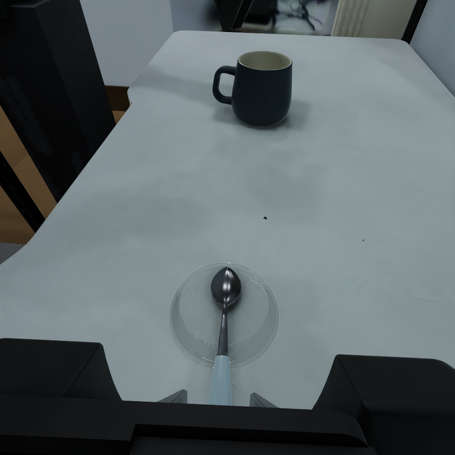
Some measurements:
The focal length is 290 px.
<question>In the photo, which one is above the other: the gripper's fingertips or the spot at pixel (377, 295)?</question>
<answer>the spot at pixel (377, 295)</answer>
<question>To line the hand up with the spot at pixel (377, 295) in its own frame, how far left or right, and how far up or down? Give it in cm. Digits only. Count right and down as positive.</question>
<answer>(14.0, 2.1)</answer>
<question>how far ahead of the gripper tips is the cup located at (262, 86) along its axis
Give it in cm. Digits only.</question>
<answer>35.2</answer>
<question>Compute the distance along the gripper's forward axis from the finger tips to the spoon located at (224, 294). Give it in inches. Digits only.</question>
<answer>4.7</answer>
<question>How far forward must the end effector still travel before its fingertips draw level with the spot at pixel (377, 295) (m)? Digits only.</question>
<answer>0.127</answer>
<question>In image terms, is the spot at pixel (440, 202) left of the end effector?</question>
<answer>no</answer>
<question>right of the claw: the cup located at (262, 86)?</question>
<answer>yes</answer>
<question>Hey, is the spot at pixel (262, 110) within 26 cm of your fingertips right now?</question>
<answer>no</answer>
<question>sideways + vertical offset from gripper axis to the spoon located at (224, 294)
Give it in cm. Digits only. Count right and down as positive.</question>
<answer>(-0.1, 1.6)</answer>
